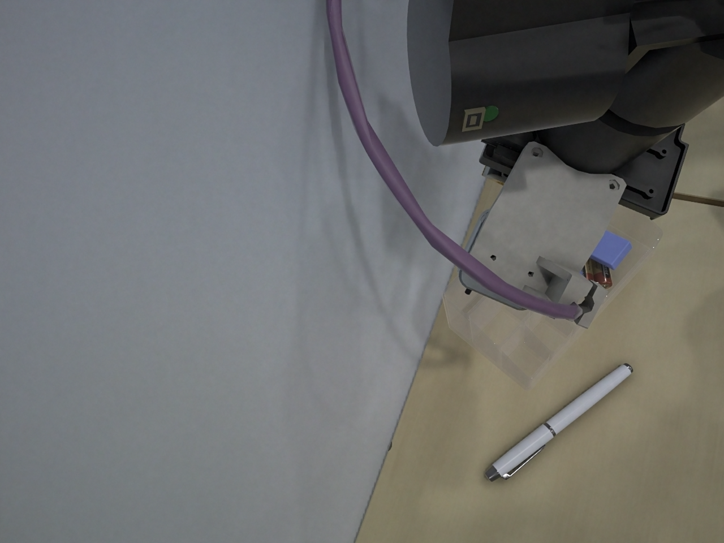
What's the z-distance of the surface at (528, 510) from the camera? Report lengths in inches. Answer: 16.3 inches
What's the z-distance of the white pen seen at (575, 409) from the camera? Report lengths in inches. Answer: 16.9 inches
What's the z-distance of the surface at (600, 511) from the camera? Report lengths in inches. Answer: 15.9 inches
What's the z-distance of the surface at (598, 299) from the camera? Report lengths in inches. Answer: 9.8 inches
